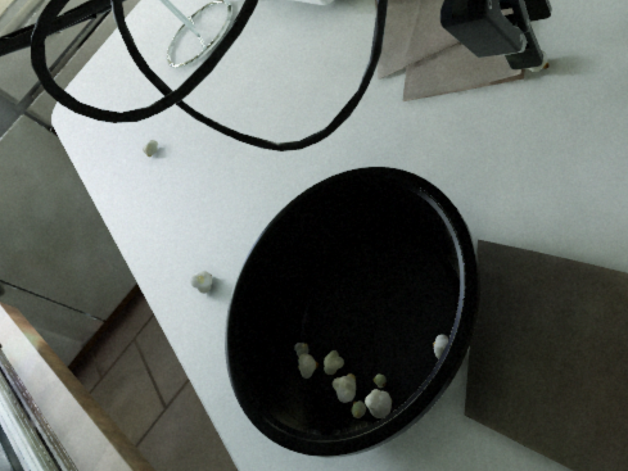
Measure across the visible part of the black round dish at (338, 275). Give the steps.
Physical span ≈ 17.6 cm
Opposite edges: (285, 447), (420, 177)
Span in pixels = √((420 − 285)² + (447 − 177)²) = 302 px
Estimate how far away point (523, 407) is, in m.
0.286
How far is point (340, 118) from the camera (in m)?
0.276
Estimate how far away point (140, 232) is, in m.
0.602
